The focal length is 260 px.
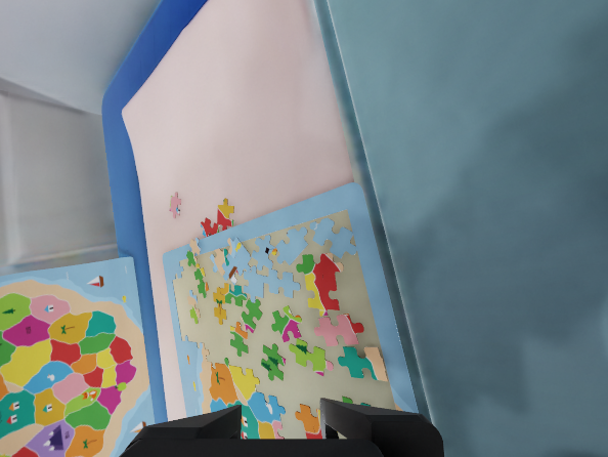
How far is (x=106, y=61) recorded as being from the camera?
0.397 m

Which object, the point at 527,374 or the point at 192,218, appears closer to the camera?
the point at 527,374

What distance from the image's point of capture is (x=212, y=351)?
282 mm

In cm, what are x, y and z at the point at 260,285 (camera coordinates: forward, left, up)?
(23.3, 4.3, -5.3)

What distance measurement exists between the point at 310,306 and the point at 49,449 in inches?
18.64

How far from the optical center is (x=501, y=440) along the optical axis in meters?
0.132

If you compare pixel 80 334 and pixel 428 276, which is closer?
pixel 428 276

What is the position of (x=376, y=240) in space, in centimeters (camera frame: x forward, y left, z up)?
(17.3, -4.4, -0.8)

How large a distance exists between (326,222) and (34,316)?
1.492 feet

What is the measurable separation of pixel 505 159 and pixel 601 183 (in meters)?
0.030

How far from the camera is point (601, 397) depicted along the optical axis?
114 mm

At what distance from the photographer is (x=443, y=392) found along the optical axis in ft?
0.479

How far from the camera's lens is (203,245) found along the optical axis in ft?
0.925

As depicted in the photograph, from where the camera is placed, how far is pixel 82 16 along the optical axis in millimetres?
319

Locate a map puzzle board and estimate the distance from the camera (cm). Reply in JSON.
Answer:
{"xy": [363, 287], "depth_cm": 18.0}

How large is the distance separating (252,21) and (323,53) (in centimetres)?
9.4

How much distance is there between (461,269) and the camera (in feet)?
0.451

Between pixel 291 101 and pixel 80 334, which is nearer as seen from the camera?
pixel 291 101
